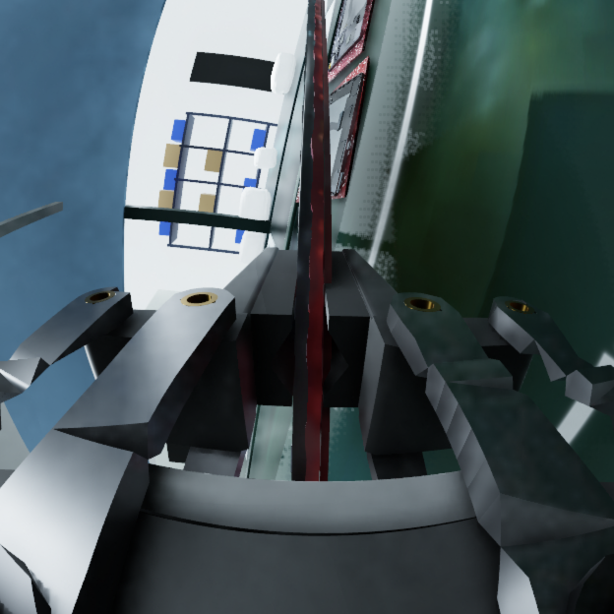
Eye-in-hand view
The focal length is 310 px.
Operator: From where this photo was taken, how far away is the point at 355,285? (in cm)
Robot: 7.1 cm.
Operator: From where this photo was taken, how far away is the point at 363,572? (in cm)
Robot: 1.5 cm.
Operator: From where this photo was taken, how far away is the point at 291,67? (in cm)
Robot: 89.8 cm.
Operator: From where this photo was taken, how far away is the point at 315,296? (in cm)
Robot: 6.6 cm.
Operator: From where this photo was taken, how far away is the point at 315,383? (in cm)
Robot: 6.2 cm.
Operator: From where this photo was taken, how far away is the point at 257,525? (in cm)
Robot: 1.9 cm.
